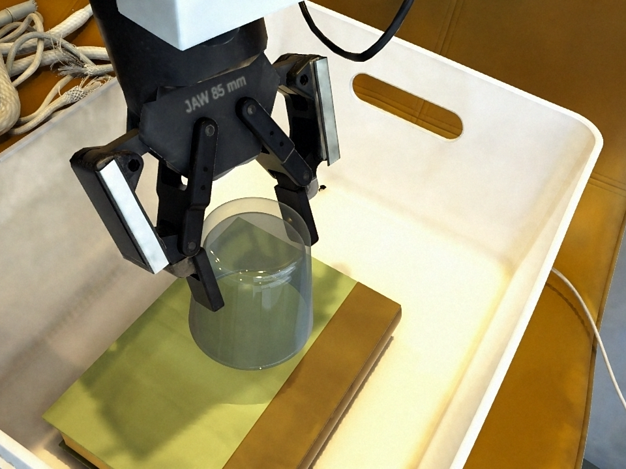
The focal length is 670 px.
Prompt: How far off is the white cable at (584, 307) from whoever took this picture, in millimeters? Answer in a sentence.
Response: Looking through the camera, the white cable at (584, 307) is about 529 mm away.

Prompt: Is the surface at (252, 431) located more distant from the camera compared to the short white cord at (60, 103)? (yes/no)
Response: no

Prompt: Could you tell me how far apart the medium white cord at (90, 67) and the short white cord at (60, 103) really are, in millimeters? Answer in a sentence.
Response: From the medium white cord at (90, 67) to the short white cord at (60, 103) it is 68 mm.

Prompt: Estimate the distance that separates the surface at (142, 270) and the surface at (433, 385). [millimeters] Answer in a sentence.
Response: The Euclidean distance from the surface at (142, 270) to the surface at (433, 385) measures 238 mm.

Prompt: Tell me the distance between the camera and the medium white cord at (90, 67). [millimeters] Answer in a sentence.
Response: The medium white cord at (90, 67) sits 707 mm from the camera.

